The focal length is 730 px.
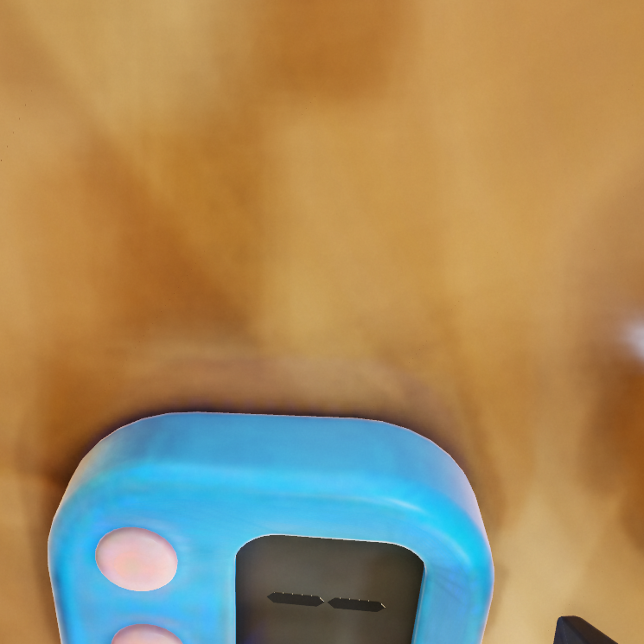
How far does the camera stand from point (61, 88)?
81 mm

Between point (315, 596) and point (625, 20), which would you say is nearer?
point (625, 20)

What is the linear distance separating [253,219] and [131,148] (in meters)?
0.02

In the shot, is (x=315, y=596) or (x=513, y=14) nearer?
(x=513, y=14)

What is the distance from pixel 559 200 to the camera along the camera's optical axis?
8.8 cm

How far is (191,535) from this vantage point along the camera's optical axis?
93 mm

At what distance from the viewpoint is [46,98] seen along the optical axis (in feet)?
0.27

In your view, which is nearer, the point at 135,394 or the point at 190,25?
the point at 190,25

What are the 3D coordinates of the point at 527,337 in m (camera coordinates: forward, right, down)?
(0.097, 0.027, 0.002)

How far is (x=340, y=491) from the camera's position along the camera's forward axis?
0.09 meters

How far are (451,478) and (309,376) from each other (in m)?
0.02

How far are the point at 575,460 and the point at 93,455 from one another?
0.07 m

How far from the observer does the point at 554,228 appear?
9.0cm

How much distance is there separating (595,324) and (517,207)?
0.067 feet

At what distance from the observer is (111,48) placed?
79 mm

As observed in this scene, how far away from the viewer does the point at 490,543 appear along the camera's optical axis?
0.12m

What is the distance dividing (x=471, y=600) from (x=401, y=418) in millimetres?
25

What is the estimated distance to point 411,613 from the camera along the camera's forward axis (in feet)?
0.33

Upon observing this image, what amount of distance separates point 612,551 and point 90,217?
0.09 metres

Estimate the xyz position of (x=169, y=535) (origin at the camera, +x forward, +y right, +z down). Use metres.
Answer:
(0.093, -0.019, 0.027)

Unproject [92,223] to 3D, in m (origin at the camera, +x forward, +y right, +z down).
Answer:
(0.089, -0.028, -0.012)
